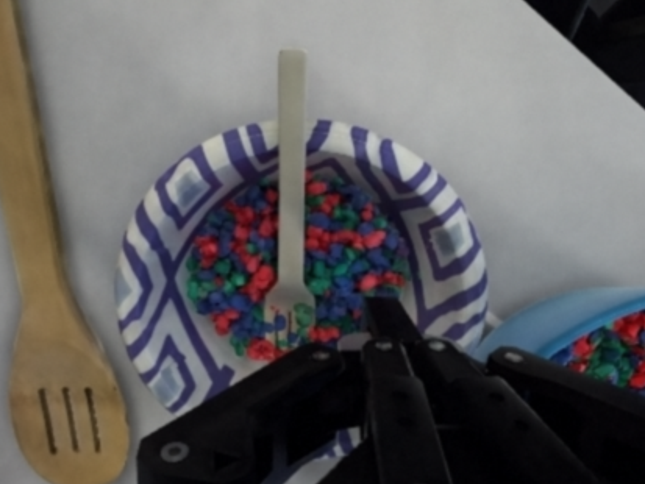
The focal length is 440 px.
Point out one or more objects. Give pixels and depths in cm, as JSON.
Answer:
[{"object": "beige utensil", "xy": [291, 180], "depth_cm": 16.0}, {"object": "wooden slotted spatula", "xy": [49, 344], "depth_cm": 20.3}]

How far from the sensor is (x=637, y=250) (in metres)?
0.220

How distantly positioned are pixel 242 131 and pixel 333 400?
9.7 centimetres

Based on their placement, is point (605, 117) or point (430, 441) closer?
point (430, 441)

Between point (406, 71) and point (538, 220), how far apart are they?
0.299ft

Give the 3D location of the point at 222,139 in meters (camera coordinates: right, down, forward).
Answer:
(-0.037, -0.036, 0.157)

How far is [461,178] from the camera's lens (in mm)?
204

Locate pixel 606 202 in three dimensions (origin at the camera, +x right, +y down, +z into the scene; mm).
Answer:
(127, -17, 212)

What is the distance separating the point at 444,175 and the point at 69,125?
0.166 metres

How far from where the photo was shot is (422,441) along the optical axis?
0.080m

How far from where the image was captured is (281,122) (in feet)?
0.489

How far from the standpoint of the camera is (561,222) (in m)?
0.213

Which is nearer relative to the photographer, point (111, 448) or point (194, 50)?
point (194, 50)

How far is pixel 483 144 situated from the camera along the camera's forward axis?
0.658ft

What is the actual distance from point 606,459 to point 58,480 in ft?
0.829

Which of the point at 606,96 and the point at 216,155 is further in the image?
the point at 606,96

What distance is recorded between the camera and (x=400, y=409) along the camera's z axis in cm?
8.8

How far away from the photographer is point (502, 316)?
22.5 cm
